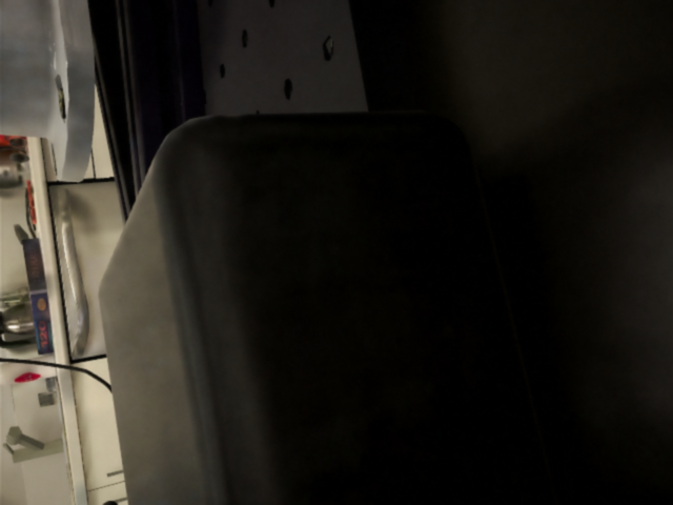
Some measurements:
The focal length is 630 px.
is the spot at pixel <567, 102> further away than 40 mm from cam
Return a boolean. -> True
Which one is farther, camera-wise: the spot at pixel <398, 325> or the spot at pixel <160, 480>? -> The spot at pixel <160, 480>.
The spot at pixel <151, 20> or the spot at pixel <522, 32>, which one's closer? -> The spot at pixel <522, 32>.
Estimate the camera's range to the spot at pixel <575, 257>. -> 102 mm.
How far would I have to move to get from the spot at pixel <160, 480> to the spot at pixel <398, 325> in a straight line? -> 55 mm.
